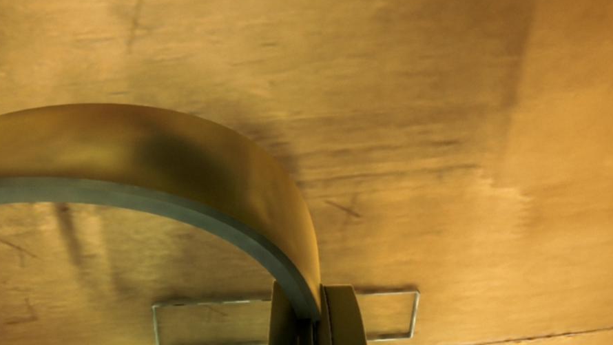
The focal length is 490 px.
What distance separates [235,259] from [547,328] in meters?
0.137

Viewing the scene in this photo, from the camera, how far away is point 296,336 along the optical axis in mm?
69

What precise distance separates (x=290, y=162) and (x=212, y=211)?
99mm

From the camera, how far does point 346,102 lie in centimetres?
15.3

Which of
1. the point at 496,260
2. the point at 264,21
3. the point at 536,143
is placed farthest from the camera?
the point at 496,260

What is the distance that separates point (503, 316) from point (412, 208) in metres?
0.070

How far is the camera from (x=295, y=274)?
0.223ft

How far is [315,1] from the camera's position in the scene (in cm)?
13.8

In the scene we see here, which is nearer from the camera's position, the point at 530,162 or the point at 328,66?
the point at 328,66

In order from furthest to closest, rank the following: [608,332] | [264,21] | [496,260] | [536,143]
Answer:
[608,332], [496,260], [536,143], [264,21]

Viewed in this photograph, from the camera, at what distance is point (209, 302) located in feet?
0.575

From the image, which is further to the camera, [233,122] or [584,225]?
[584,225]

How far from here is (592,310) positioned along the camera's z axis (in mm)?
208

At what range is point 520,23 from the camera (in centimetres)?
14.9

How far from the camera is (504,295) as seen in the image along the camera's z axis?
198 millimetres

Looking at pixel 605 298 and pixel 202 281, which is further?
pixel 605 298

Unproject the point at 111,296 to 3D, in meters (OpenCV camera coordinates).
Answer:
(-0.070, 0.045, 0.172)

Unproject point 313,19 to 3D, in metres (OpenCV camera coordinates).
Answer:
(0.002, -0.044, 0.140)

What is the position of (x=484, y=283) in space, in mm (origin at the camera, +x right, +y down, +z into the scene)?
(70, 44, 193)

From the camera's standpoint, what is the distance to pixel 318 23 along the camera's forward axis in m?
0.141

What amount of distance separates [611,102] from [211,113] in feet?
0.431

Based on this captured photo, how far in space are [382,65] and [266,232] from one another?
9.8cm

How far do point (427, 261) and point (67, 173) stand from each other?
0.152 meters
